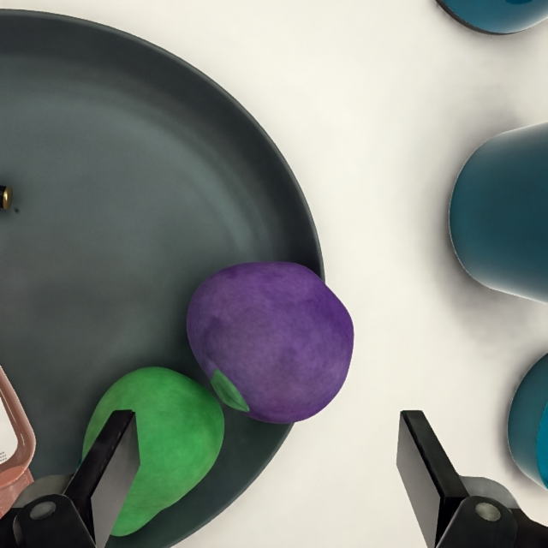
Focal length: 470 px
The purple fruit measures 7 cm across.
